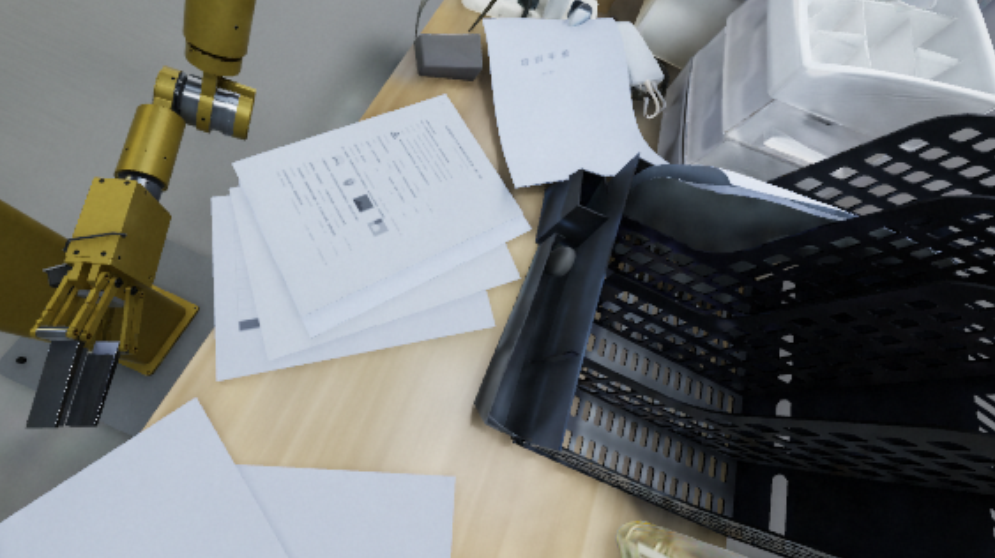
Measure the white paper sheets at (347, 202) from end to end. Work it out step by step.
Real size ≈ 29.5 cm
Endpoints: (267, 239), (477, 143)
Size in pixels = √((477 − 267)² + (239 − 143)²) = 231 px
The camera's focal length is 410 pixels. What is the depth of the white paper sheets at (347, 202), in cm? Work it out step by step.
Depth = focal length × real size / size in pixels = 410 × 29.5 / 231 = 52.4 cm
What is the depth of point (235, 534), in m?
0.369
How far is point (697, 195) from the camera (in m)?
0.429
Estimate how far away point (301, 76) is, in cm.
145.5
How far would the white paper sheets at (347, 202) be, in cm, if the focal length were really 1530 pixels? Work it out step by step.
Depth = focal length × real size / size in pixels = 1530 × 29.5 / 231 = 195.4 cm
